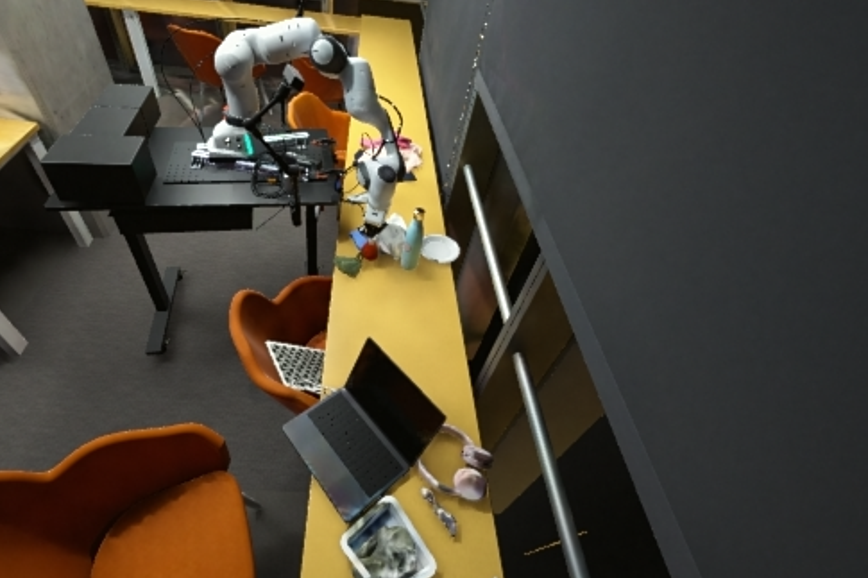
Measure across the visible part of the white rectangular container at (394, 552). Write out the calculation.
Physical span ~ 16.5 cm
Opposite edges: (352, 572), (416, 532)
Span in the image = sqrt((416 - 352)**2 + (572 - 532)**2) = 75 px
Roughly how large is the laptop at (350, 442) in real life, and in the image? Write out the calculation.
Physical span ~ 34.6 cm
Opposite edges: (315, 478), (412, 381)
Span in the image = sqrt((412 - 315)**2 + (478 - 381)**2) = 137 px
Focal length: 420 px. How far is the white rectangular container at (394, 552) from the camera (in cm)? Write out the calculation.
Depth = focal length * physical span / span in the image = 420 * 16.5 / 75 = 92.4 cm
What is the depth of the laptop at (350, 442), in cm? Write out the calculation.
Depth = focal length * physical span / span in the image = 420 * 34.6 / 137 = 106.1 cm
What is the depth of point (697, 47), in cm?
54.8
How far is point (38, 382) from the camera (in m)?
1.940
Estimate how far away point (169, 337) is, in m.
2.179
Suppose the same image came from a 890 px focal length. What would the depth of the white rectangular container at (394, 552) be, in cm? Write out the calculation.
Depth = focal length * physical span / span in the image = 890 * 16.5 / 75 = 195.8 cm
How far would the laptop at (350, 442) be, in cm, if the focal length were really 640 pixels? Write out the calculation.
Depth = focal length * physical span / span in the image = 640 * 34.6 / 137 = 161.6 cm
